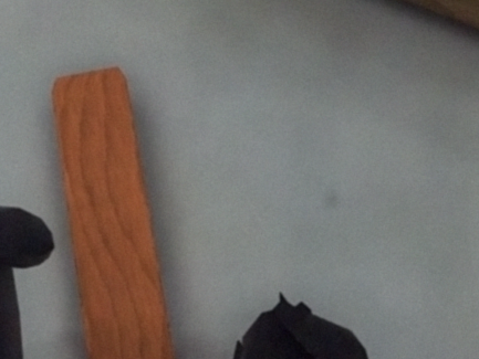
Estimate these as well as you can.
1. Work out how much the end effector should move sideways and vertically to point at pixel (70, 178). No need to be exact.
0.01 meters to the left, then 0.02 meters up
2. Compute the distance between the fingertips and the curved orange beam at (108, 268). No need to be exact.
Around 0.02 meters
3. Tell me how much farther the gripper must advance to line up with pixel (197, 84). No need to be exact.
Around 0.06 meters
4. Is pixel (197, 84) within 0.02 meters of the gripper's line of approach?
No
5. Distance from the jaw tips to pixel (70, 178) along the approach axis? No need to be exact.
Around 0.03 meters
